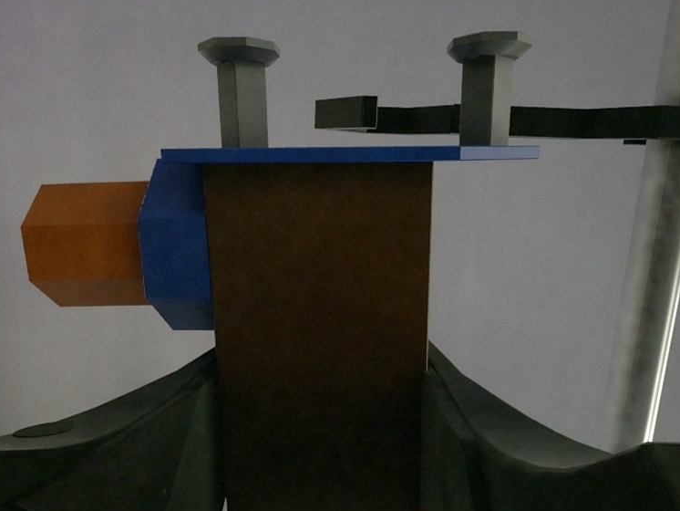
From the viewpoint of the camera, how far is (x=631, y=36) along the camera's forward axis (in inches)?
17.78

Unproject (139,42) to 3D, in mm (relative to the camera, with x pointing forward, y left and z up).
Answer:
(454, 198, 210)

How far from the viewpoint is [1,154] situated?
1.561 ft

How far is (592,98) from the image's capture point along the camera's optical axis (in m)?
0.463

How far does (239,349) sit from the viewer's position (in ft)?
0.358

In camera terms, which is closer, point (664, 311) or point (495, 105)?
point (495, 105)

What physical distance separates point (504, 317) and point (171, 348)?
0.370m

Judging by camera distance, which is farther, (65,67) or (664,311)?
(65,67)

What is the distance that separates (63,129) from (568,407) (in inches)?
24.55

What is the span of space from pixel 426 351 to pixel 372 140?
1.281 feet

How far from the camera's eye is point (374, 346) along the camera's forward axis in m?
0.107

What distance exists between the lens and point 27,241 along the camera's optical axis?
113 millimetres

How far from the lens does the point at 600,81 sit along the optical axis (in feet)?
1.508

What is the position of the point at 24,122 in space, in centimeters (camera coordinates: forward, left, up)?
(47.0, 32.1, 13.5)

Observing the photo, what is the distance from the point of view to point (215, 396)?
0.112 meters

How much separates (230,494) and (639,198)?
0.556 ft

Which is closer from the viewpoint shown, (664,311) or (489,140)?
(489,140)
